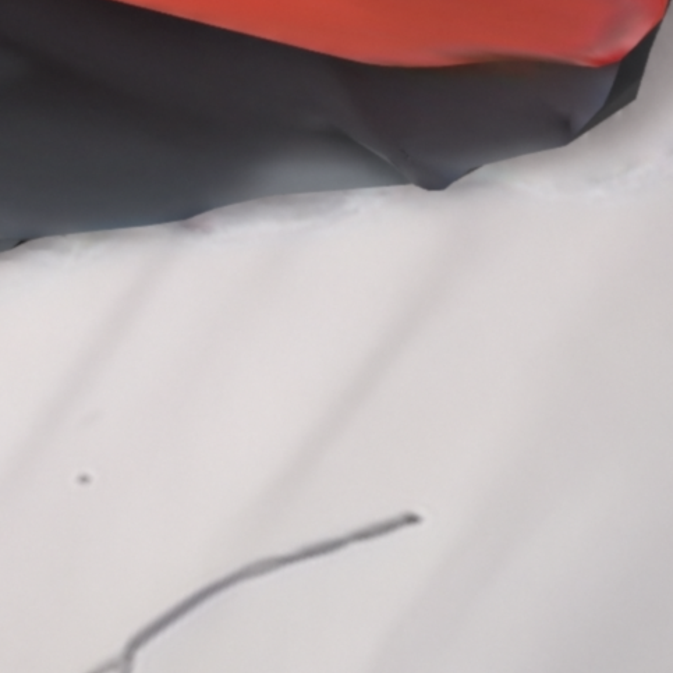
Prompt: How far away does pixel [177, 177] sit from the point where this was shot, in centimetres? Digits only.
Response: 19.0

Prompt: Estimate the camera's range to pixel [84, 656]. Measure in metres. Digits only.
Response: 0.213

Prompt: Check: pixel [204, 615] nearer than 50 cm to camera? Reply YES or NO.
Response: YES.

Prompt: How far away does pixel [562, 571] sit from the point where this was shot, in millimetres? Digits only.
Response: 218

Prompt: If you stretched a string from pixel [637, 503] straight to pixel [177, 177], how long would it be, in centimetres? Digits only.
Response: 7.3

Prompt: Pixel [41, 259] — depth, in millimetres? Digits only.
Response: 203

